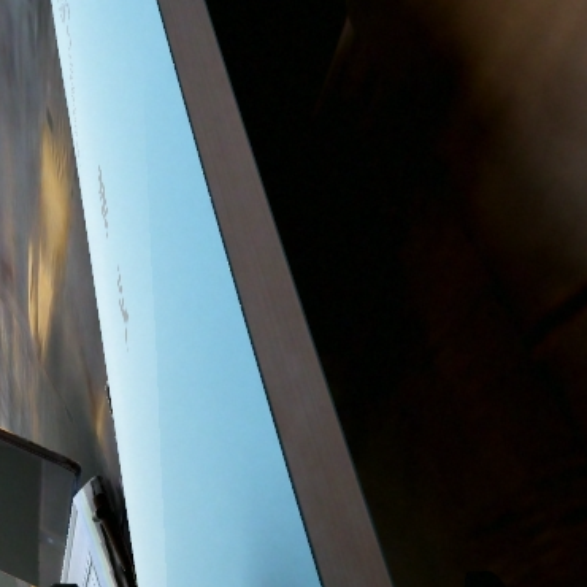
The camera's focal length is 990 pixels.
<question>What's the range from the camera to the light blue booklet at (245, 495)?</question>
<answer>0.115 metres</answer>
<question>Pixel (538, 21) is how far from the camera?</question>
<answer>0.145 metres</answer>
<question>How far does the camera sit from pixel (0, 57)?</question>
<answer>0.549 metres</answer>
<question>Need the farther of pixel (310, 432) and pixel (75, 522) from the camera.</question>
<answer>pixel (75, 522)</answer>
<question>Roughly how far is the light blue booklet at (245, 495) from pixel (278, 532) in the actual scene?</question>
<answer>0.014 metres</answer>
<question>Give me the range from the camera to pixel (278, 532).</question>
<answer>0.102 metres</answer>
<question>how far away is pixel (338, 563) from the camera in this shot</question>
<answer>0.093 metres</answer>
